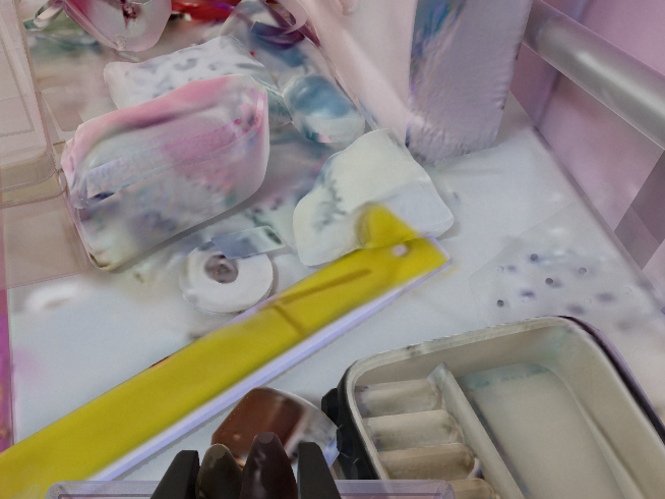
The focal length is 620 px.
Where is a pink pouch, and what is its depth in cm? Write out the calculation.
Pixel: (224, 159)
Endpoints: (70, 207), (268, 128)
Size in pixels = √((268 - 70)² + (207 - 128)²) = 213 px
Real size ≈ 9.6 cm
Distance = focal length × real size / size in pixels = 620 × 9.6 / 213 = 27.9 cm
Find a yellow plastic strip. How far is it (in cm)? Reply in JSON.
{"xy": [70, 443], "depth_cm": 22.1}
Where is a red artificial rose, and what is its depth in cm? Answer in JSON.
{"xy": [123, 0], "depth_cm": 34.3}
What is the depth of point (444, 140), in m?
0.318
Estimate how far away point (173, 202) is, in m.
0.276
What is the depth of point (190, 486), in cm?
9.5
